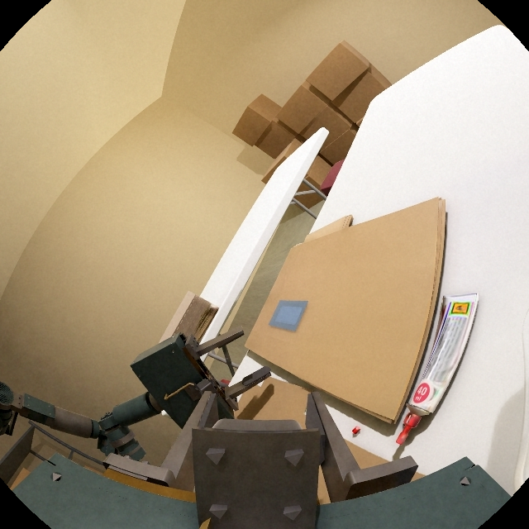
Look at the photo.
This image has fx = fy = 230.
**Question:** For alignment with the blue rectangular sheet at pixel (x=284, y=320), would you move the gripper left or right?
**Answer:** Right.

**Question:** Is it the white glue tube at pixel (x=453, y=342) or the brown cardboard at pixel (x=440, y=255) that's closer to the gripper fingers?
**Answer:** The white glue tube.

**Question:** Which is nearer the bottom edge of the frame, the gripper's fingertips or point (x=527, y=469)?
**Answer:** Point (x=527, y=469).

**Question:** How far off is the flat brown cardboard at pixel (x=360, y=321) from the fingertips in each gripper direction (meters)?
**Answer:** Right by 0.112 m, up by 0.021 m, forward by 0.123 m.

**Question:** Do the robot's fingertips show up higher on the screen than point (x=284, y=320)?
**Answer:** No.

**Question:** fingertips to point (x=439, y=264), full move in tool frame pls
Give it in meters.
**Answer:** Right by 0.179 m, up by 0.087 m, forward by 0.069 m.

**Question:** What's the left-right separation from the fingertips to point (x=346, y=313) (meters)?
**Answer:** Right by 0.104 m.

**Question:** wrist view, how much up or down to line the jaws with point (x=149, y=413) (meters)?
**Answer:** Down by 0.140 m.

